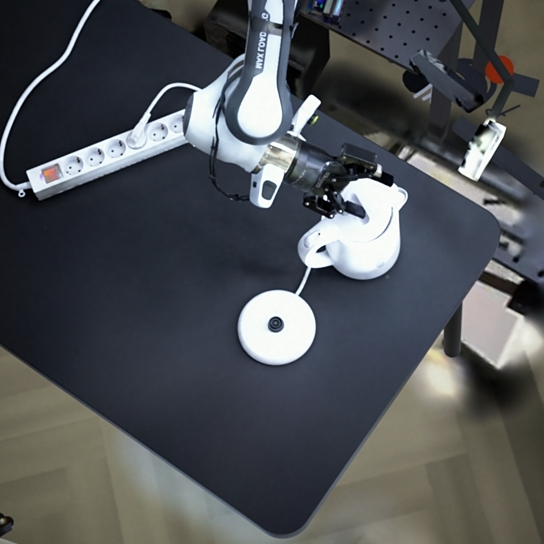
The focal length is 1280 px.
**Question:** What depth would a depth sensor at the camera report for the white power strip cable located at (71, 44)?
**Answer:** 2.48 meters.

**Question:** Say the depth of the spot at pixel (231, 135).
**Answer:** 1.97 meters.

**Question:** Where along the depth axis is the spot at pixel (310, 253), counting from the camera?
**Answer:** 2.16 meters.

**Question:** What's the distance from my viewpoint to the spot at pixel (84, 308)?
**Answer:** 2.29 meters.

**Question:** Compute the norm of the vector from the white power strip cable located at (71, 44) to the spot at pixel (84, 308).
**Answer:** 0.54 meters.

